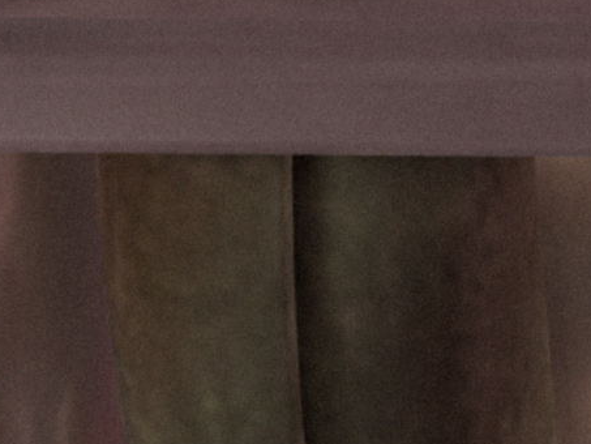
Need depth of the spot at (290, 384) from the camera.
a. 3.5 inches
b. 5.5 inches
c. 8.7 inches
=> a
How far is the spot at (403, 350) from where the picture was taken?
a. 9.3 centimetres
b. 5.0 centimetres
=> a
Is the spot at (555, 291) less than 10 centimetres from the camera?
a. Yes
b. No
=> b
